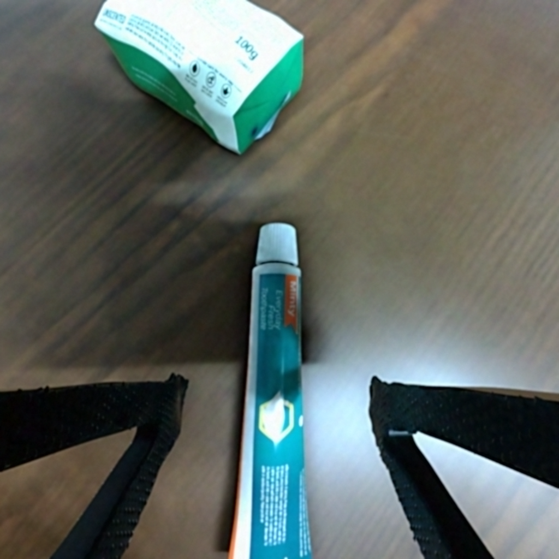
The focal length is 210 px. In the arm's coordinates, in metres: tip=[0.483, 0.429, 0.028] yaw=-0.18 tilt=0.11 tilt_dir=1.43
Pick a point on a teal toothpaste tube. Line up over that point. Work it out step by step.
Teal toothpaste tube: at (261, 512)
Where the gripper would land: (275, 392)
Error right in the picture ≈ -0.006 m
Error up in the picture ≈ -0.041 m
Picture right, in the arm's axes = (cos(yaw), sin(yaw)) = (cos(-0.18), sin(-0.18)) = (0.984, -0.179)
Picture up, in the arm's axes = (-sin(yaw), cos(yaw)) = (0.179, 0.984)
Move = error right * picture right + error up * picture up = -0.006 * (0.984, -0.179) + (-0.041) * (0.179, 0.984) = (-0.013, -0.039) m
Goal = tip + move = (0.483, 0.429) + (-0.013, -0.039) = (0.470, 0.390) m
Length of the move = sqrt((-0.013)^2 + (-0.039)^2) = 0.041 m
Lined up before the move (within 0.02 m)? 0.041 >= 0.02, so no
